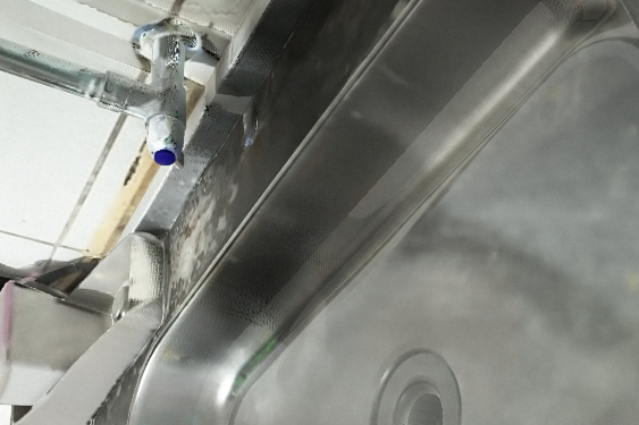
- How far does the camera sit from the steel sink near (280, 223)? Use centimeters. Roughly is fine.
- 57 centimeters
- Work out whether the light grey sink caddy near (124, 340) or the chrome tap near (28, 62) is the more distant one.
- The light grey sink caddy
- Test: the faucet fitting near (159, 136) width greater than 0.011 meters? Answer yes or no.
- Yes
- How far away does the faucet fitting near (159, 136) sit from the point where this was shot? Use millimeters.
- 532 millimeters
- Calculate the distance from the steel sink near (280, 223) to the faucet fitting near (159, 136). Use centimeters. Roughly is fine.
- 10 centimeters
